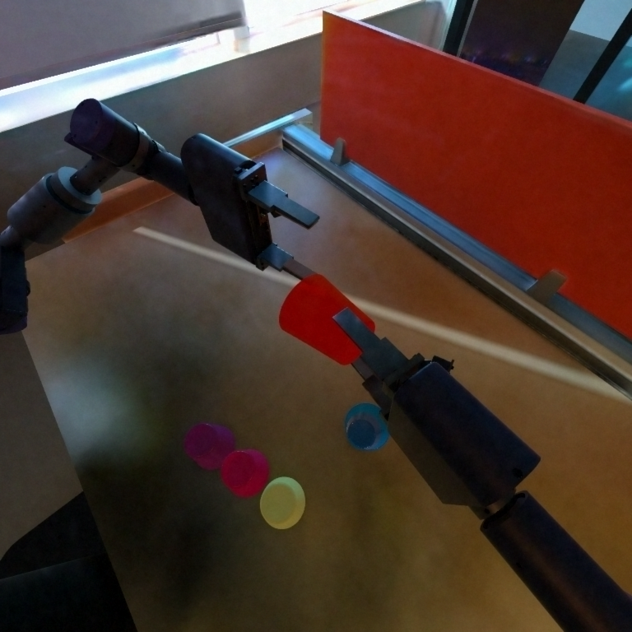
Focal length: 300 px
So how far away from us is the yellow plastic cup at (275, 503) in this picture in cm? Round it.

Looks like 47 centimeters.

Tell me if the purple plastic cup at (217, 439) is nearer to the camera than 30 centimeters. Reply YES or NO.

NO

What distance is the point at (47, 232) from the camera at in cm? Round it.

48 centimeters.

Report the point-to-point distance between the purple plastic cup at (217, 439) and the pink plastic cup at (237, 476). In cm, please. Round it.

roughly 7 centimeters

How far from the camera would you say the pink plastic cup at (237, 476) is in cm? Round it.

Roughly 48 centimeters from the viewpoint.

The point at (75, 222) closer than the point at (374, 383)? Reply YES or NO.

NO

